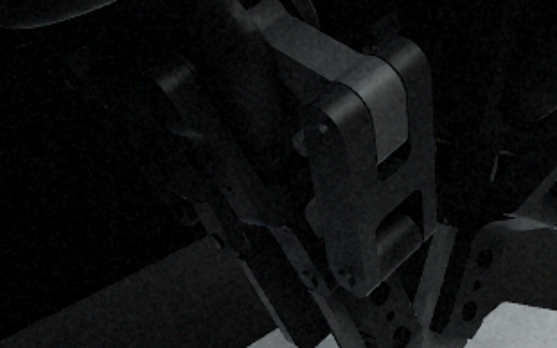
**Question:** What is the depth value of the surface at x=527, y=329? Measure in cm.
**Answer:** approx. 44.6 centimeters

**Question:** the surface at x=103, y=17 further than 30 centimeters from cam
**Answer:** no

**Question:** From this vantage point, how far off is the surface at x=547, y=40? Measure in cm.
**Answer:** approx. 24.7 centimeters

